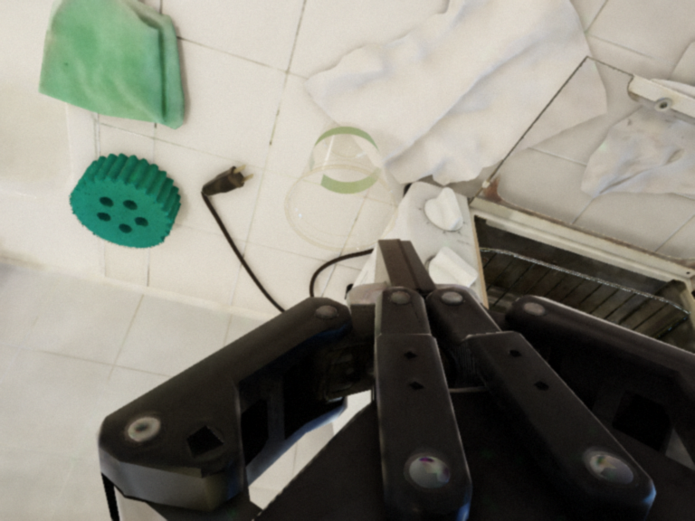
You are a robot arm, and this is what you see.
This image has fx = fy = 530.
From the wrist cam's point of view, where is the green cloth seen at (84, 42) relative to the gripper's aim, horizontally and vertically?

It needs 0.207 metres left and 0.055 metres up.

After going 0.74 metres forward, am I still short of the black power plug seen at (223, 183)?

no

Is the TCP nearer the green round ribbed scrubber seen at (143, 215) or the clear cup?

The clear cup is nearer.

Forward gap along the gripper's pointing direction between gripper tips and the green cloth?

Approximately 0.345 metres.

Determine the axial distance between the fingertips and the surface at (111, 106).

0.352 metres ahead.

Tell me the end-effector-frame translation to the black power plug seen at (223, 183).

Shift 0.108 metres left, 0.081 metres down and 0.379 metres forward.

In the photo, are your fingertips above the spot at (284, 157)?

No.

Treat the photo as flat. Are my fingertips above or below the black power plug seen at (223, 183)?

The fingertips appear below the black power plug seen at (223, 183) in the photo.

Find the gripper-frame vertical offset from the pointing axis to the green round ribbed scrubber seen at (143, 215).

Move the gripper 0.113 metres down.

